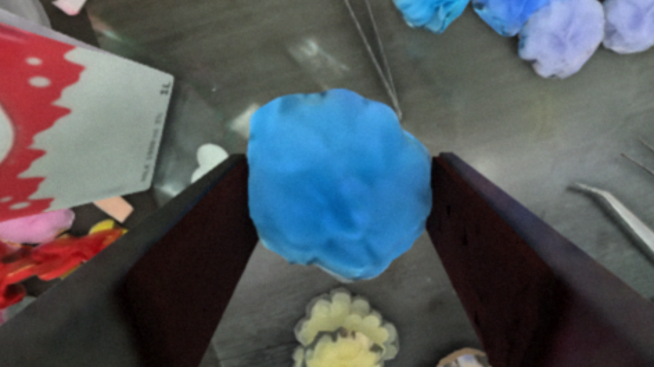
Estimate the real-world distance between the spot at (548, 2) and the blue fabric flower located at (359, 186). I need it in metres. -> It comes to 0.189m.
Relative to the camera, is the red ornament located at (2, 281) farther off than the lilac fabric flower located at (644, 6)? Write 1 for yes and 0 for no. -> 1
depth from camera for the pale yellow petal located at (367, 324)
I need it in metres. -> 0.202m.
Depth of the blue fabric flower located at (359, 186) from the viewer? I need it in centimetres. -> Somewhere near 6.5cm.
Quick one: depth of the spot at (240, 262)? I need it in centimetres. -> Maybe 6.5cm.
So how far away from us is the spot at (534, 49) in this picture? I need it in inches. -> It's roughly 6.5in from the lens.
